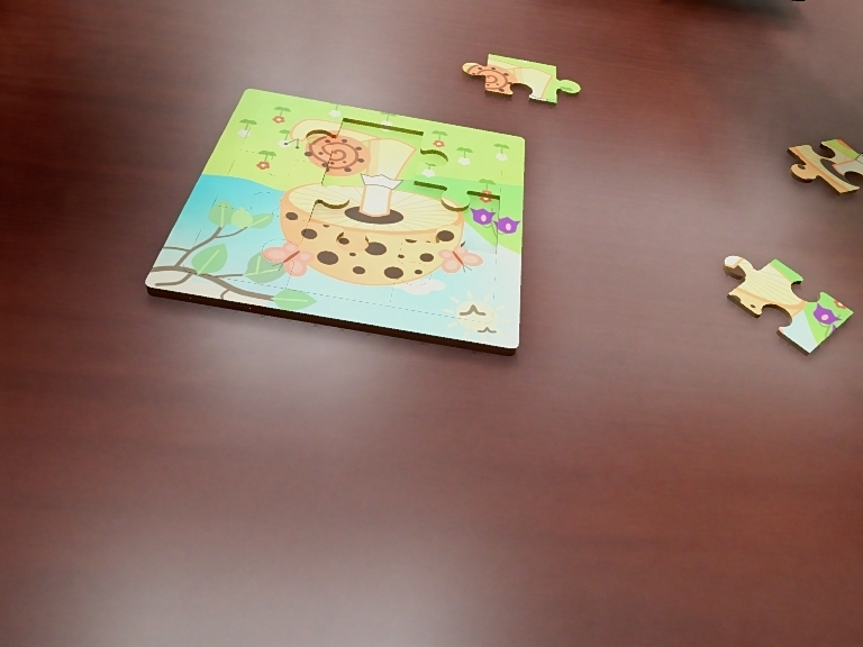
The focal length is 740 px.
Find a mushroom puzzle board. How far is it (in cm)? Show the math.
Position in the image: (377, 175)
Opposite edges: (192, 190), (521, 246)
Size in pixels = √((521 - 192)² + (246 - 190)²) = 334 px
Real size ≈ 14.4 cm
Depth = focal length × real size / size in pixels = 740 × 14.4 / 334 = 31.9 cm
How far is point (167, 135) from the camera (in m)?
0.349
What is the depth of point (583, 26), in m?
0.487
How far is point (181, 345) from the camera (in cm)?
26.8
